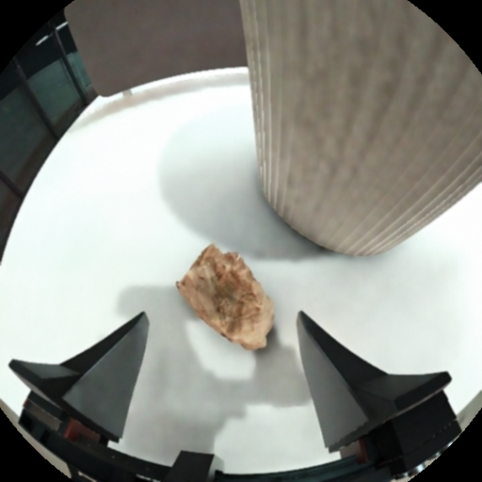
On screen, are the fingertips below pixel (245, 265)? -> yes
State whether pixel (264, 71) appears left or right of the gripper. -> right
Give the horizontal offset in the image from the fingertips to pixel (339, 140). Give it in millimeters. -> right 56
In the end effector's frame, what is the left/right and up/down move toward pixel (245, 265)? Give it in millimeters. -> right 14, then up 21
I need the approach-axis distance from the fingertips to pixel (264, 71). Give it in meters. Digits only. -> 0.025
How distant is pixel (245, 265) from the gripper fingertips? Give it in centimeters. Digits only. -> 3.7
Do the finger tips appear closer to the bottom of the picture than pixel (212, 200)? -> yes
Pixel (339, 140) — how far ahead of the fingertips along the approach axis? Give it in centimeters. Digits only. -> 0.5
